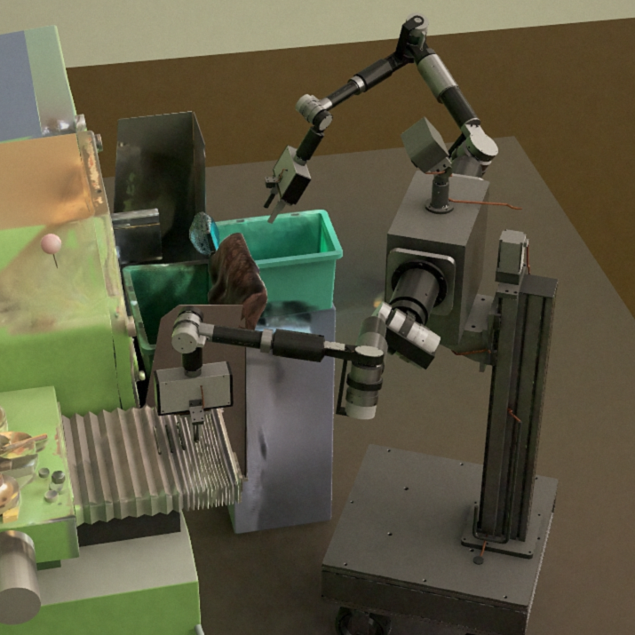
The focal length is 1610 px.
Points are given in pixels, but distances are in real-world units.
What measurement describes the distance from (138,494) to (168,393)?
20.9cm

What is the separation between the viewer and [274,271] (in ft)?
13.916

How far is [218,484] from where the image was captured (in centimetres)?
324.2

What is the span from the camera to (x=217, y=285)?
12.264 ft

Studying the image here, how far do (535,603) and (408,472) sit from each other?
53.6cm

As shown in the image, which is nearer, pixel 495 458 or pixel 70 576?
pixel 70 576

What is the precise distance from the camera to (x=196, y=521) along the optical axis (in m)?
4.811

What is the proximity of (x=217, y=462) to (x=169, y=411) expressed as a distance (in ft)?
0.495

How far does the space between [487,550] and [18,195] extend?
158.2 cm

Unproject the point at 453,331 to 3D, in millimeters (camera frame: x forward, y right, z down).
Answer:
(3752, 316, 33)

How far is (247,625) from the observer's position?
447.0 cm

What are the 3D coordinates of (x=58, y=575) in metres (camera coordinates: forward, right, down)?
(3.221, -0.518, 0.516)

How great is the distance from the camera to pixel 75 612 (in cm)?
318.5

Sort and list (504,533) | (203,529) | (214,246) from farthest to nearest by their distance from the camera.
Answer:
(203,529), (504,533), (214,246)

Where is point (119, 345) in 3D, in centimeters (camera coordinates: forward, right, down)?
(335.3, -41.2, 5.7)

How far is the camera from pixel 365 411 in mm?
3114

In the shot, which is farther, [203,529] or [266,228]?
[203,529]

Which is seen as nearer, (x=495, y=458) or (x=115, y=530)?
(x=115, y=530)

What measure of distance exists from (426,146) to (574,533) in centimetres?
165.8

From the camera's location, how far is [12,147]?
3579 mm

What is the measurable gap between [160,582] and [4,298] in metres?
0.657

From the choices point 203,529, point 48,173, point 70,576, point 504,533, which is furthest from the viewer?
point 203,529

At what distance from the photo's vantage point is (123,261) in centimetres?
396.3
